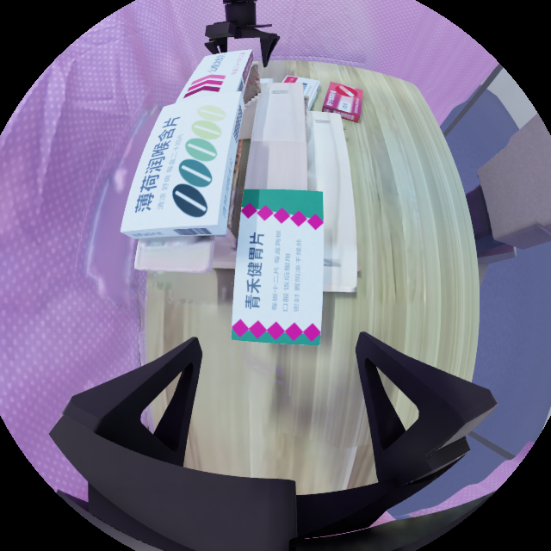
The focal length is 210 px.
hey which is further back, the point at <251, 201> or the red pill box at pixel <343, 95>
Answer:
the red pill box at pixel <343, 95>
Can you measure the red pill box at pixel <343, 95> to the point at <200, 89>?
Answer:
approximately 33.6 centimeters
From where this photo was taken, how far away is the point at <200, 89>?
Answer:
approximately 14.4 centimeters
